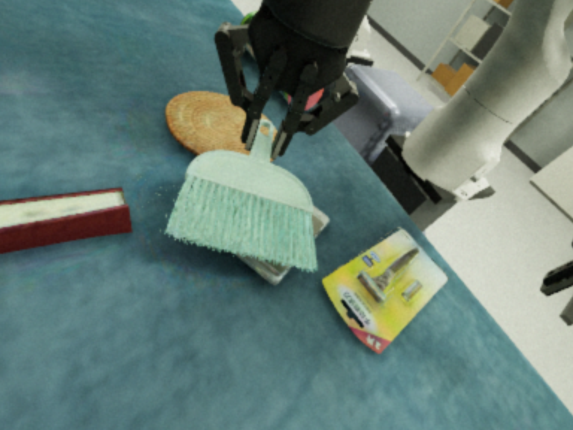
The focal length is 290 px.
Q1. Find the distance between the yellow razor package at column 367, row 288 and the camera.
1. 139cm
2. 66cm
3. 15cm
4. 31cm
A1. 4. 31cm

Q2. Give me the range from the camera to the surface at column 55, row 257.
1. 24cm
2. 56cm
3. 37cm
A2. 1. 24cm

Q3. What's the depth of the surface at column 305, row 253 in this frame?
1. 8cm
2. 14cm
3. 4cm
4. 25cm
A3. 4. 25cm

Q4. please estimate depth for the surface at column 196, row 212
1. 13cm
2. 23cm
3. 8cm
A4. 2. 23cm

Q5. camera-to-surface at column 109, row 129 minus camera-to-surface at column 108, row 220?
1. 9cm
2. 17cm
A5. 1. 9cm

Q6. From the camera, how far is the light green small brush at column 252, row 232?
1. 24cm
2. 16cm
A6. 1. 24cm

